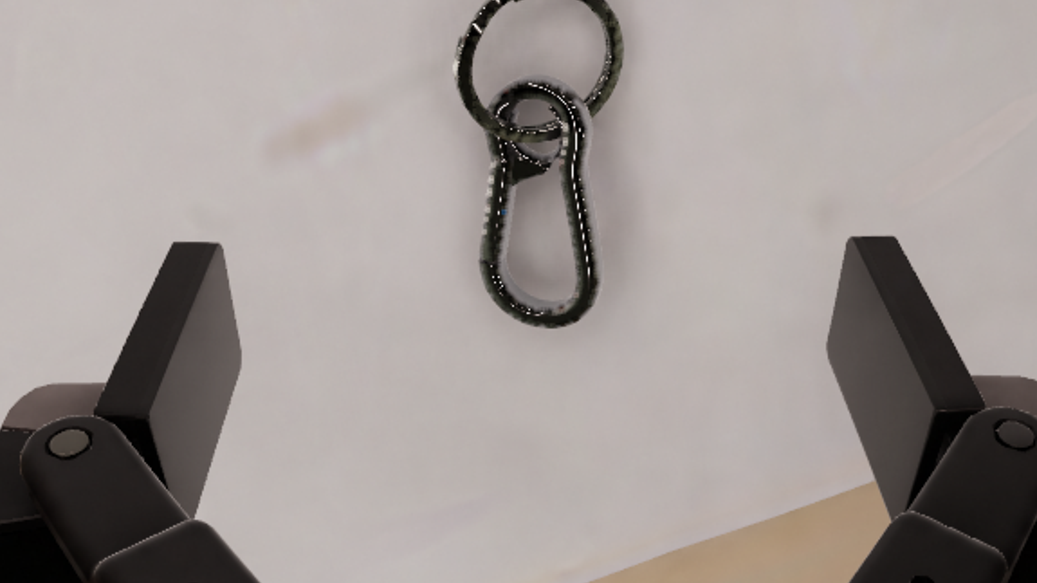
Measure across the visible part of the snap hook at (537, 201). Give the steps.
Physical span ~ 2.0 cm
Opposite edges: (485, 201), (593, 201)
Span in pixels = 593 - 485 = 108 px
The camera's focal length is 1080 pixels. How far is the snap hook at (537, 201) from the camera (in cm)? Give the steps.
Depth = focal length * physical span / span in pixels = 1080 * 2.0 / 108 = 20.0 cm
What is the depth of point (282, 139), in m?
0.194
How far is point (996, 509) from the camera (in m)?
0.094
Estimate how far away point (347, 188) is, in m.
0.198
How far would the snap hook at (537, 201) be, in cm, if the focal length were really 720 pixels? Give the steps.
Depth = focal length * physical span / span in pixels = 720 * 2.0 / 108 = 13.3 cm
